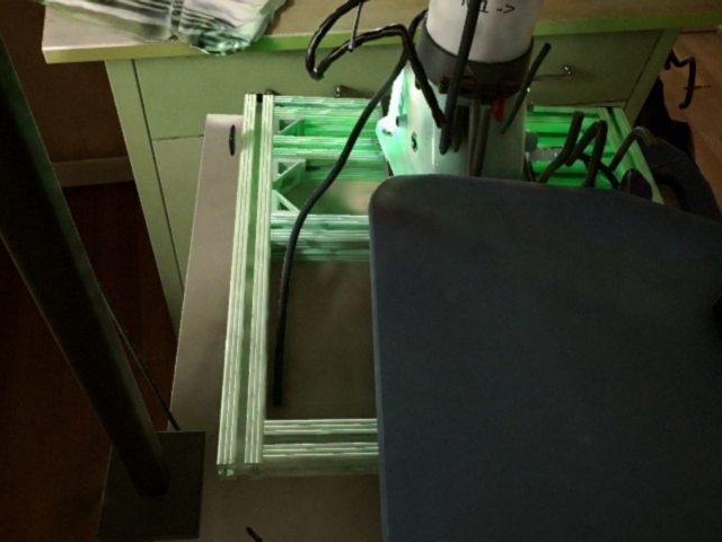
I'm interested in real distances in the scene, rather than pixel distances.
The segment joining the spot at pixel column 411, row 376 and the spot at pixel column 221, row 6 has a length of 25 inches.
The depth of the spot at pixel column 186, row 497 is 22 inches.
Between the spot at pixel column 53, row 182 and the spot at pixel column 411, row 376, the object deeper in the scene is the spot at pixel column 411, row 376.
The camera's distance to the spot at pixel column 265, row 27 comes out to 35 inches.
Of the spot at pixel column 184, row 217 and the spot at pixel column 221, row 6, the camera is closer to the spot at pixel column 221, row 6.
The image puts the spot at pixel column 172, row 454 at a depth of 23 inches.
